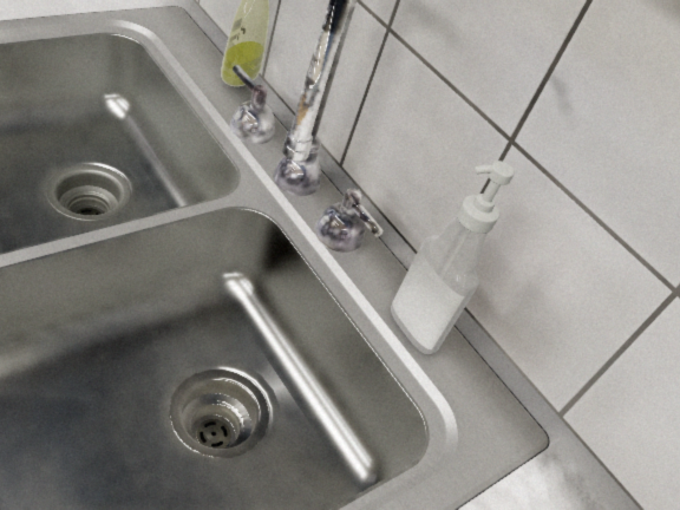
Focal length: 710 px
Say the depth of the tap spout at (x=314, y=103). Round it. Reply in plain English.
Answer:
That's 56 cm.
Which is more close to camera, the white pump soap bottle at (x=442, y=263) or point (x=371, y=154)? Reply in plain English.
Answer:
The white pump soap bottle at (x=442, y=263) is closer.
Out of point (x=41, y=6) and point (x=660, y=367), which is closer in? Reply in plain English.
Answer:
Point (x=660, y=367) is in front.
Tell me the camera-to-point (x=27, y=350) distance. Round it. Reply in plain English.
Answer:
Close to 76 cm.
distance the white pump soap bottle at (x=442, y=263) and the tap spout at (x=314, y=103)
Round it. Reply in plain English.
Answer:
Best guess: 21 cm.
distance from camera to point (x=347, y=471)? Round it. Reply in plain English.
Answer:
Somewhere near 77 cm.
